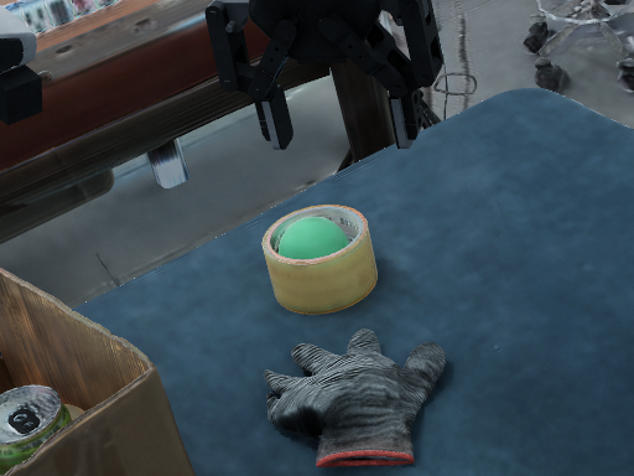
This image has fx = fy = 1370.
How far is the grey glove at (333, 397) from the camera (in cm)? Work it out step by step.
Physical size ≈ 12.6 cm
Edge pixels: (266, 399), (429, 396)
Size in the image = √((429 - 266)² + (399 - 396)²) = 163 px
Depth = focal length · physical size / size in the image = 1370 · 12.6 / 163 = 105.9 cm
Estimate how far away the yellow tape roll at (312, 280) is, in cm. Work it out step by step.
Physical size ≈ 8.9 cm
Edge pixels: (268, 272), (372, 246)
Size in the image = √((372 - 268)² + (272 - 246)²) = 107 px
Depth = focal length · physical size / size in the image = 1370 · 8.9 / 107 = 114.0 cm
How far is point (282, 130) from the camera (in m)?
0.883
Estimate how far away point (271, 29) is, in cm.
83.3
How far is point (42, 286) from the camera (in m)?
2.691
